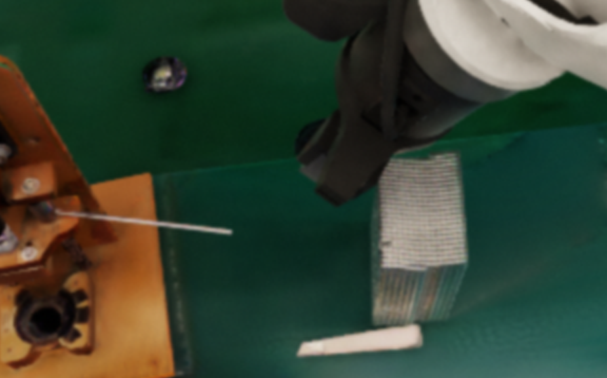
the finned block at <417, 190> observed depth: 0.552 m.
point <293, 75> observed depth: 0.759 m.
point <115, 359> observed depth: 0.603 m.
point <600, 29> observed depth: 0.225 m.
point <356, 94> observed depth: 0.386 m.
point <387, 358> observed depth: 0.615 m.
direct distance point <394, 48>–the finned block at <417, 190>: 0.229 m.
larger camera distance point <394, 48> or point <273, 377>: Point <273, 377>.
